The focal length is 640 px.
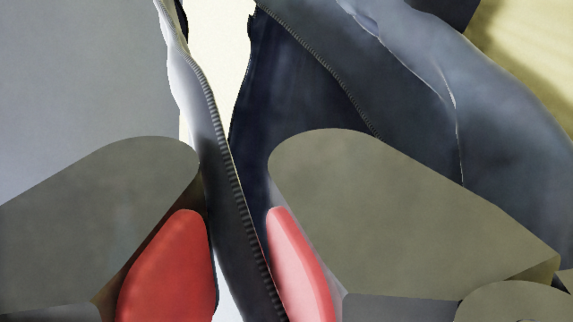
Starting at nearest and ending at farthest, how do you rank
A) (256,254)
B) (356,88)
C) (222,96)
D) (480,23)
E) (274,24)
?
1. (256,254)
2. (480,23)
3. (356,88)
4. (274,24)
5. (222,96)

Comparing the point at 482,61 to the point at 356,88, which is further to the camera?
the point at 356,88

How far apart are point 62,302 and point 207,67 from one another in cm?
47.7

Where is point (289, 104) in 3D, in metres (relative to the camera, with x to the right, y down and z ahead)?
(0.002, -0.031, 0.348)

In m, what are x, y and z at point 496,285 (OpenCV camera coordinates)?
(0.031, 0.019, 0.096)

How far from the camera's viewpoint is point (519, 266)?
102 millimetres

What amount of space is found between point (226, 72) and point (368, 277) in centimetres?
41.3

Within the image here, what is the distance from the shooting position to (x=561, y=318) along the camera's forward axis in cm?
9.0

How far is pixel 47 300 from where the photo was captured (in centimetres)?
10.1

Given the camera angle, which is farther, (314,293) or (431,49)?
(431,49)

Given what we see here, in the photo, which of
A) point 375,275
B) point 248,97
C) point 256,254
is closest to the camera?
point 375,275

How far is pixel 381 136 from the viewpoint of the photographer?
21.7 cm

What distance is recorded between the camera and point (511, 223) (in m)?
0.110

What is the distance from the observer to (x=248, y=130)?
39.9cm

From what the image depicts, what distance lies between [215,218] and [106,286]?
3.7 centimetres

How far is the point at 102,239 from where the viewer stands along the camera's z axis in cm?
11.2

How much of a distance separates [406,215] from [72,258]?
0.058 meters

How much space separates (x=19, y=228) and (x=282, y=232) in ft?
0.155

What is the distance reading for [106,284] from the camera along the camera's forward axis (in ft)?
0.337

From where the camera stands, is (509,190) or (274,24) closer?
(509,190)

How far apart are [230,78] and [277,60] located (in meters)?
0.130

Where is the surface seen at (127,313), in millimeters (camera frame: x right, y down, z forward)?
(-26, 25, 105)

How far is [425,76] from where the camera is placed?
0.191m
